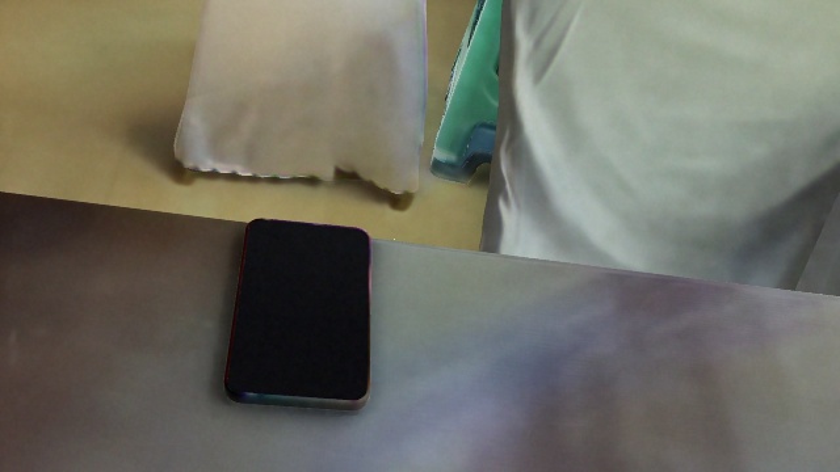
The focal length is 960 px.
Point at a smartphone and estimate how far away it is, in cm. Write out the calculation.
Pixel: (284, 304)
Edges: (233, 309), (371, 320)
Span in pixels = √((371 − 233)² + (320 − 309)²) = 138 px
Actual span ≈ 9.0 cm
Distance = focal length × actual span / span in pixels = 960 × 9.0 / 138 = 62.6 cm
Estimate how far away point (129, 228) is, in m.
0.680
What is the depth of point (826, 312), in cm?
73.7
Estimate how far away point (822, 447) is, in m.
0.641
